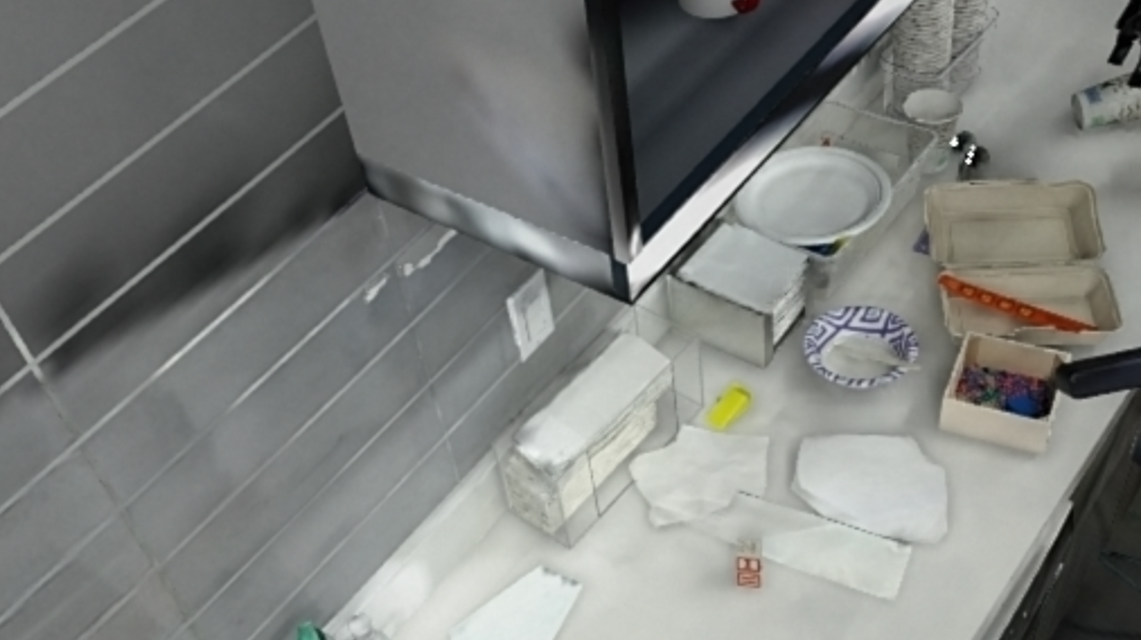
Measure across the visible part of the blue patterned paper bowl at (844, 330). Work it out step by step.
Actual size ≈ 15.4 cm
Edges: (802, 347), (917, 347)
Size in pixels = 917 - 802 = 115 px
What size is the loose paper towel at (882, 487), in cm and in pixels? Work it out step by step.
Actual size ≈ 19.2 cm
Edges: (792, 487), (946, 487)
Size in pixels = 946 - 792 = 154 px
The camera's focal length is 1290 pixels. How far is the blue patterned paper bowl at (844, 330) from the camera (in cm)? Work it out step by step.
Depth = focal length × actual size / size in pixels = 1290 × 15.4 / 115 = 172.7 cm
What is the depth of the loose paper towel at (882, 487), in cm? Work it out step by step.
Depth = focal length × actual size / size in pixels = 1290 × 19.2 / 154 = 160.8 cm
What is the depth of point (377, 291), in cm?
141.1
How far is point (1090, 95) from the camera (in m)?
2.036
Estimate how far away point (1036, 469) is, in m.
1.669
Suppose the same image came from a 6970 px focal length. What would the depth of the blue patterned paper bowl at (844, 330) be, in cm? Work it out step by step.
Depth = focal length × actual size / size in pixels = 6970 × 15.4 / 115 = 933.4 cm
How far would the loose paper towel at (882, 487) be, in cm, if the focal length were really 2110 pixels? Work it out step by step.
Depth = focal length × actual size / size in pixels = 2110 × 19.2 / 154 = 263.1 cm
